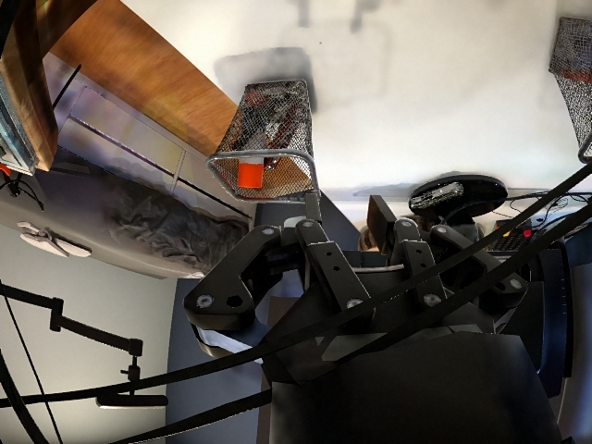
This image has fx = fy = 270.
Tell me the horizontal and vertical moves to align the end effector with the gray pen holder at (215, 155). (in mm) Just the number. Positive means right and down.

(-97, -21)

Is the spot at pixel (280, 90) less than 200 millimeters away from the gripper tips or not?

yes

Find the gripper displacement, left-right and up-down in the camera view, that aligns it with the spot at pixel (460, 142). (in mm) Just the number. Use signs: + is right and down.

(+198, -21)

Depth reading at the gray pen holder at (215, 155), in mm? Just the number.

214

gripper-frame offset to the spot at pixel (357, 128), in mm? Just the number. Count right and down and forward as positive.

(+50, -25, +184)

If the hand keeps moving straight where it points, how far until the fingertips are level with the spot at pixel (460, 142), in mm? Just the number.

168

